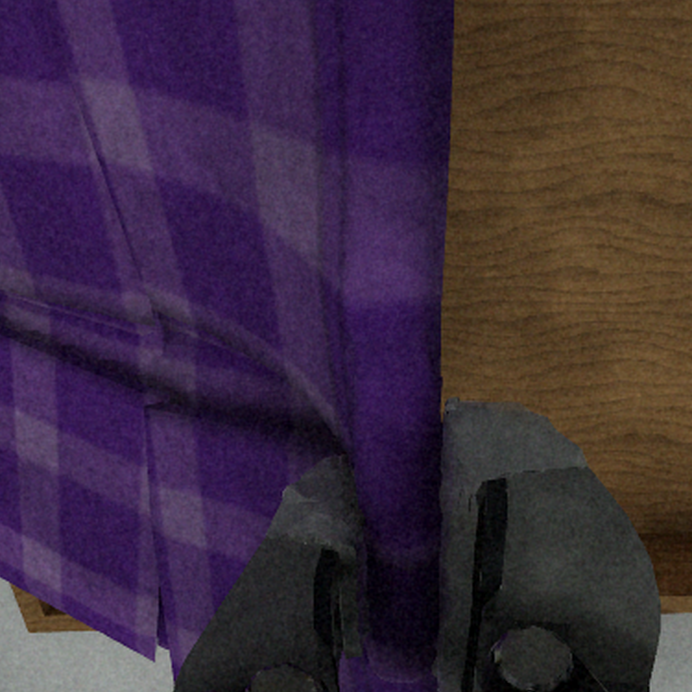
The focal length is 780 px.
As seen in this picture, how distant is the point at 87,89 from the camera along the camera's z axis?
0.145 m

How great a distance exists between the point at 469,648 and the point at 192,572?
0.095 metres

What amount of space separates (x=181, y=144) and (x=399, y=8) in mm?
50

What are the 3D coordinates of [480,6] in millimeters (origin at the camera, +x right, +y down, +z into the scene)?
(35, -85, 219)

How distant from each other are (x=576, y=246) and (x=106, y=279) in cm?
14.0

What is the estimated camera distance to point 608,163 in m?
0.233

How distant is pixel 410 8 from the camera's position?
9.9 centimetres

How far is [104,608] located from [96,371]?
2.75 inches

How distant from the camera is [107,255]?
0.167 meters

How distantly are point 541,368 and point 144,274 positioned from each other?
0.141 meters

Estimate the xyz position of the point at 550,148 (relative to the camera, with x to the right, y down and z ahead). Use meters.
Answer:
(0.057, -0.053, 0.232)

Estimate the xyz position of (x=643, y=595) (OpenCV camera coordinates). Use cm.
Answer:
(3.2, 2.7, 8.2)

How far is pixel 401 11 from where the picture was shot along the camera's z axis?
3.92 inches

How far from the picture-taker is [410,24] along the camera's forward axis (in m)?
0.100

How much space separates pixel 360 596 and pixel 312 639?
17 millimetres

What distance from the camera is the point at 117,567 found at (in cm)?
19.9

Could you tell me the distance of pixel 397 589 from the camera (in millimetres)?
112

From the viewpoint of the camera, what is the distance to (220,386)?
175 millimetres
